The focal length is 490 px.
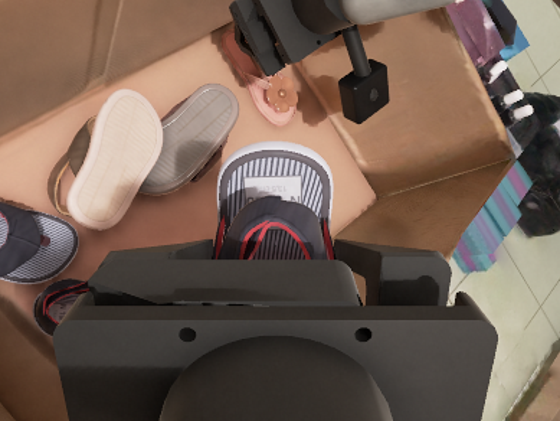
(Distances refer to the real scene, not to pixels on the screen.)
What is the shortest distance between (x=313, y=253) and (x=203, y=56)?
1.443 ft

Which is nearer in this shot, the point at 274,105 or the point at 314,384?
the point at 314,384

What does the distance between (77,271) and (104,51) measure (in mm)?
201

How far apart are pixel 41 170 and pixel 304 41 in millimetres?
268

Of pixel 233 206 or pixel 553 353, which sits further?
pixel 553 353

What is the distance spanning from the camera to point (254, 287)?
0.124m

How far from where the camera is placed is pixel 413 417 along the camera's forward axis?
0.119 meters

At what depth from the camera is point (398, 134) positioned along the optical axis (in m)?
0.544

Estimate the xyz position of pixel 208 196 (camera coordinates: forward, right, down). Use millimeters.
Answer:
(524, -78, -15)

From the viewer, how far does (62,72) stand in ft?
1.336

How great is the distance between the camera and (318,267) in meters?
0.130

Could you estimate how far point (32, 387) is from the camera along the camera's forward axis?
41.9cm

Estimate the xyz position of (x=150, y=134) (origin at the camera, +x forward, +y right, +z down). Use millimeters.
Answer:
(459, -122, -71)

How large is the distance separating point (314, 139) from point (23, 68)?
337 mm

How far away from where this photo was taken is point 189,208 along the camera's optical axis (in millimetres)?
512

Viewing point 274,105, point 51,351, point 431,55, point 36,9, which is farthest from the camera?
point 274,105

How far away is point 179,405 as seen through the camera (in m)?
0.100
